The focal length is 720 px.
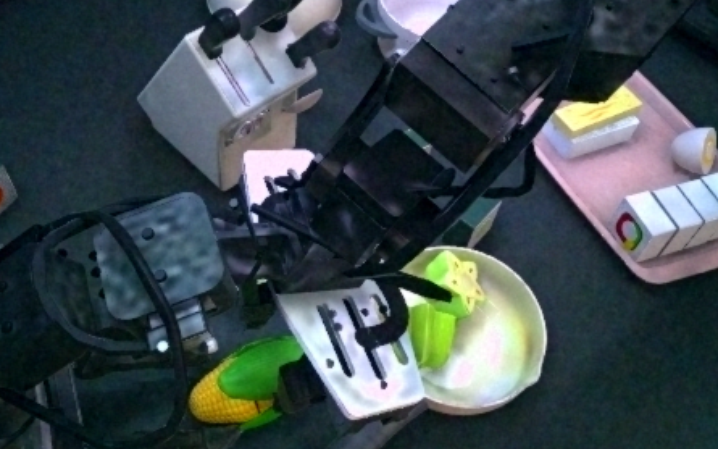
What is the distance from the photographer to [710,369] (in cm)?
50.1

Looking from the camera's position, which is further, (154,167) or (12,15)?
(12,15)

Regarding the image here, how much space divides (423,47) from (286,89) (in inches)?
8.99

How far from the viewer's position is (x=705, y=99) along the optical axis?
0.67m

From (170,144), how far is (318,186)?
1.032ft

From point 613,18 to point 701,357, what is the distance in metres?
0.32

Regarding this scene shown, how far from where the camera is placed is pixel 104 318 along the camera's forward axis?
393mm

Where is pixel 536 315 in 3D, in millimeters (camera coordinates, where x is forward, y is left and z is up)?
(481, -118, -60)

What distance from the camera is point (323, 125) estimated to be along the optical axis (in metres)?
0.60

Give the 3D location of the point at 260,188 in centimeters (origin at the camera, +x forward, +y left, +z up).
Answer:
(36.2, 5.0, 1.8)

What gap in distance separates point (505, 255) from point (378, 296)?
212 mm

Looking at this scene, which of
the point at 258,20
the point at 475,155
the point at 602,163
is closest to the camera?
the point at 475,155

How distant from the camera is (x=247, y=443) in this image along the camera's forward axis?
43.9 cm

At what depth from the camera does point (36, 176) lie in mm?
538

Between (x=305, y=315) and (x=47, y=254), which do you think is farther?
(x=305, y=315)

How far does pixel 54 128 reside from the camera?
1.863 ft

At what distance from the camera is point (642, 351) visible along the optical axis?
0.50 meters
